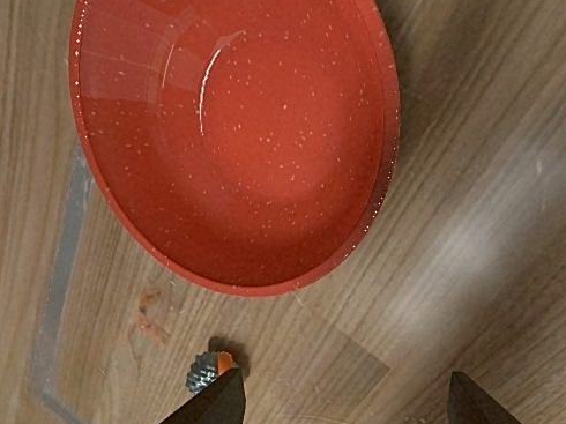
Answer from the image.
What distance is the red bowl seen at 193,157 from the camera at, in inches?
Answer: About 9.6 in.
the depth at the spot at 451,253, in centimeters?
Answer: About 18.8 cm.
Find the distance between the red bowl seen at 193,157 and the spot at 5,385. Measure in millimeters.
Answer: About 395 mm.
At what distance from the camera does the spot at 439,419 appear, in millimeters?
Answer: About 212 mm.
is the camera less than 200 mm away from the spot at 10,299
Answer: No.
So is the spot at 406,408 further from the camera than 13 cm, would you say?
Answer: Yes.
